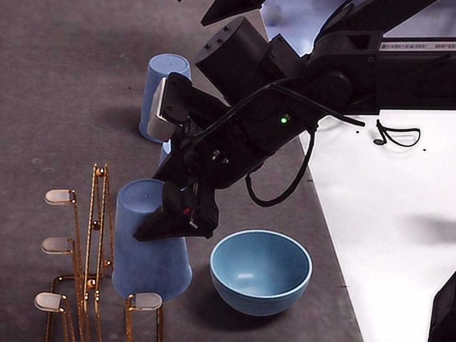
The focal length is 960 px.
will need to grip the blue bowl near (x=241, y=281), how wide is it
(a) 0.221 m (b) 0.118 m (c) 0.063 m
(b) 0.118 m
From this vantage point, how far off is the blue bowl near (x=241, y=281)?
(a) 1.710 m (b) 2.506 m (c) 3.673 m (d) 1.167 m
(d) 1.167 m
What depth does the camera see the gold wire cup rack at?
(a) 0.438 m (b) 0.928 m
(b) 0.928 m
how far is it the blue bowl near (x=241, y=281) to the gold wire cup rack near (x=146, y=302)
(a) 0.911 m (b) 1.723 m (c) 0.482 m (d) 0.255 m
(d) 0.255 m
